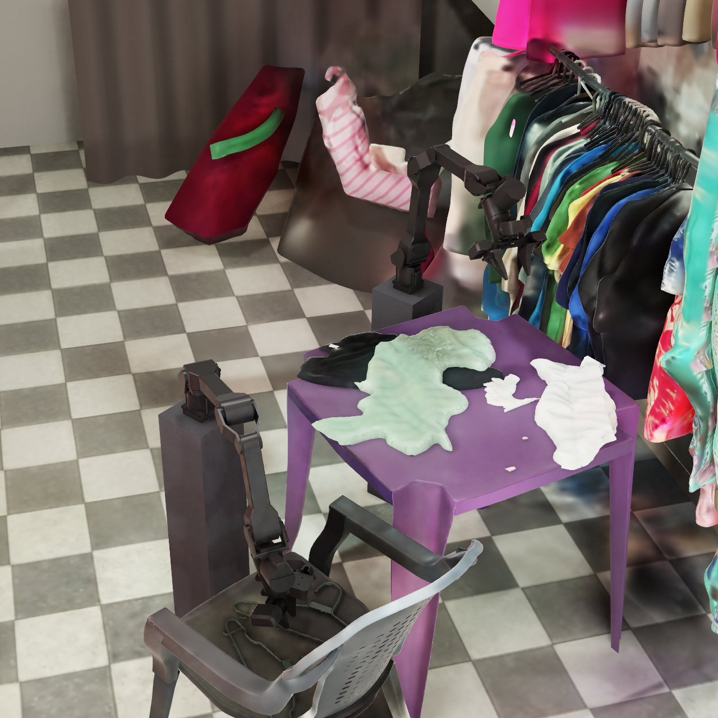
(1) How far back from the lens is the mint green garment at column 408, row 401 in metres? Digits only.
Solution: 2.98
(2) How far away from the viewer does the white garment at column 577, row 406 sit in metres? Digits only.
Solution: 2.91
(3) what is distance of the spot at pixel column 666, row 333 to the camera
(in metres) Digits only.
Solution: 2.91
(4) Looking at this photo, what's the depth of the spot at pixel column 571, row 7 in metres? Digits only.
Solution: 3.63
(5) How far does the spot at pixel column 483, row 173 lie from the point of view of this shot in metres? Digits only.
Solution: 3.03
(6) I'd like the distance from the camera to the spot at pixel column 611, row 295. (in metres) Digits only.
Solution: 3.09
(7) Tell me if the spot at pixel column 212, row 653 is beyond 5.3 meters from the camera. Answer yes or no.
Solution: No.
